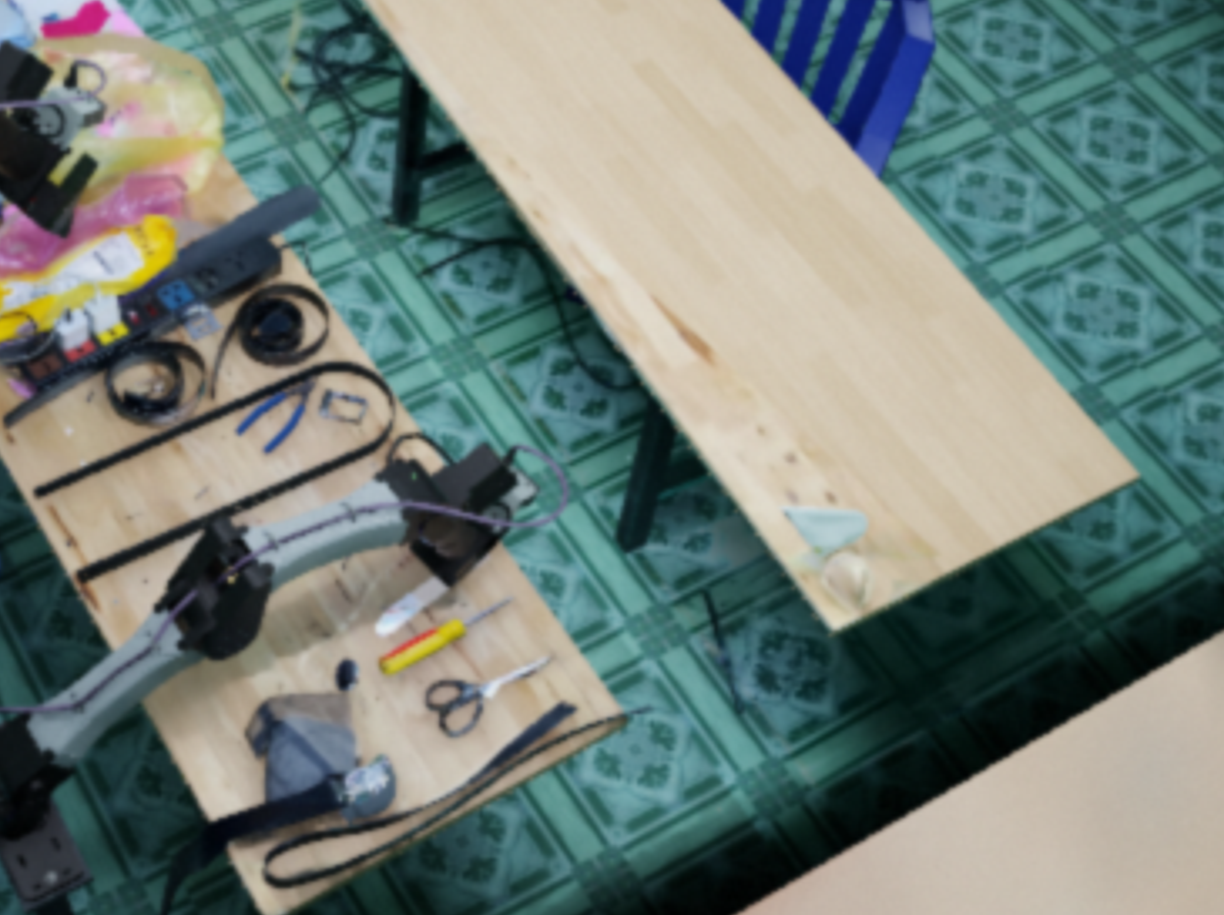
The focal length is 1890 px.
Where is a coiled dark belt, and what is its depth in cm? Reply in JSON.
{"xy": [249, 343], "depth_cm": 245.8}
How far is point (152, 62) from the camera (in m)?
2.624
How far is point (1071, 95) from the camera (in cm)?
353.6
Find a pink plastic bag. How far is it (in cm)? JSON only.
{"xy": [132, 199], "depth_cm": 244.1}
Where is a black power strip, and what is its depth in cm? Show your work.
Position in the image: (206, 279)
Opposite edges: (23, 378), (277, 251)
Size in the image = sqrt((277 - 23)^2 + (378 - 251)^2) = 284 px
Actual size: about 38.0 cm
Depth = focal length * actual size / size in the image = 1890 * 38.0 / 284 = 252.9 cm
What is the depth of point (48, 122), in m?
2.196
